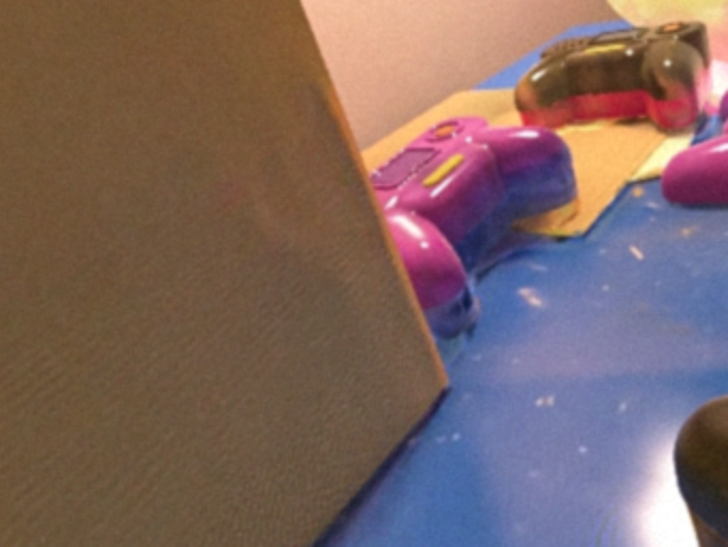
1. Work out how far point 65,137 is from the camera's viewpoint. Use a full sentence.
Seen from the camera, point 65,137 lies at a depth of 0.132 m.
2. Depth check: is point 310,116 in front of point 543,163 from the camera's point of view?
yes
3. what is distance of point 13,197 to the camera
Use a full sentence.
Looking through the camera, point 13,197 is about 0.129 m away.
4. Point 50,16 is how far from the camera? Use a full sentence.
The depth of point 50,16 is 0.127 m.
